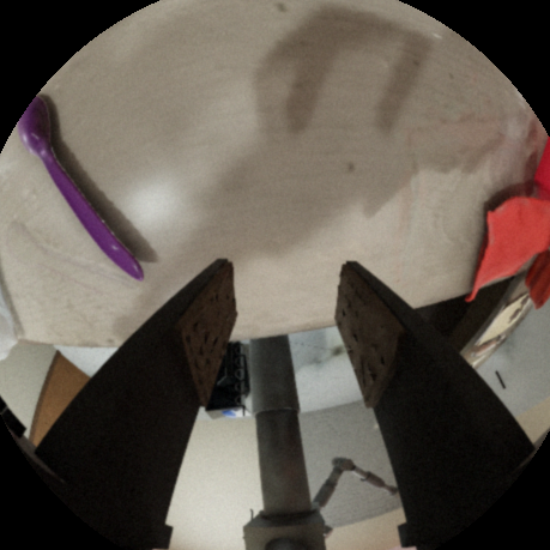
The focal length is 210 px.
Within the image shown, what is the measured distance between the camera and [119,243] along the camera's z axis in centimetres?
10.7

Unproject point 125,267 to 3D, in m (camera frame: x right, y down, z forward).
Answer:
(-0.101, -0.006, 0.118)

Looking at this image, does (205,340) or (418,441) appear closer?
(418,441)

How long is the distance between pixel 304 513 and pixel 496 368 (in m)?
0.859

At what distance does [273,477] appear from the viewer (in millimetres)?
375

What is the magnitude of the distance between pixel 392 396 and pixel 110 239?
0.153 meters

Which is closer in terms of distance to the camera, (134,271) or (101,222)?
(101,222)

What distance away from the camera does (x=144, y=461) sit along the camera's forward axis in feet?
0.061

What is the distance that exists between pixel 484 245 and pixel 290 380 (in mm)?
634

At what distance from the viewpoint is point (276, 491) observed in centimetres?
34.0

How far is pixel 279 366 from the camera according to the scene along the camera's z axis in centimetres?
64.7

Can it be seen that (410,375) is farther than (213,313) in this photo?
No

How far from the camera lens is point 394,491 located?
0.498m

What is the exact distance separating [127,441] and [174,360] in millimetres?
19

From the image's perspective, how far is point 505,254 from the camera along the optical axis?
0.128 metres

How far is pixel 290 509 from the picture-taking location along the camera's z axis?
29.2 cm

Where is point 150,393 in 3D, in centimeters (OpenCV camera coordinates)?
(-2.0, 1.8, 2.6)
